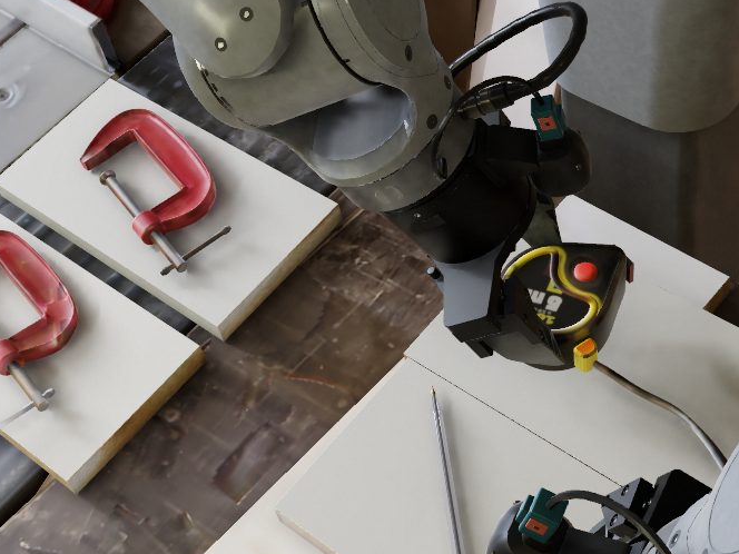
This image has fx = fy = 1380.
Operator: Estimate the distance that separates the black yellow tape measure at <575, 318> and the spot at <652, 114>. Use a full sentence.
Robot: The black yellow tape measure at <575, 318> and the spot at <652, 114> sit about 271 mm from each other.
Operator: Less than 1200 mm from the camera: is that where the black yellow tape measure at <575, 318> is?
Robot: Yes.
Operator: Tell me the distance between the spot at <102, 261> and the spot at <245, 553>. Use a full sentence.
Robot: The distance from the spot at <102, 261> to the spot at <245, 553> is 289 mm.
Operator: The spot at <417, 97> — depth? Use a full sentence.
Robot: In this image, the depth of the spot at <417, 97> is roughly 623 mm.
Operator: Estimate depth: the spot at <563, 474>. Use a full sentence.
Robot: The picture puts the spot at <563, 474> at a depth of 771 mm.
Operator: Say how far the spot at <563, 474> is from the spot at <325, 220>. Use a full sentence.
Robot: The spot at <325, 220> lies at a distance from the spot at <563, 474> of about 281 mm.
Operator: Depth of the spot at <102, 261> from the viewer? Use a full sentence.
Robot: Looking through the camera, the spot at <102, 261> is about 993 mm away.
Operator: Give me the range from the camera to the spot at <652, 114>. Use a full sentence.
Robot: Judging by eye, the spot at <652, 114> is 976 mm from the camera.
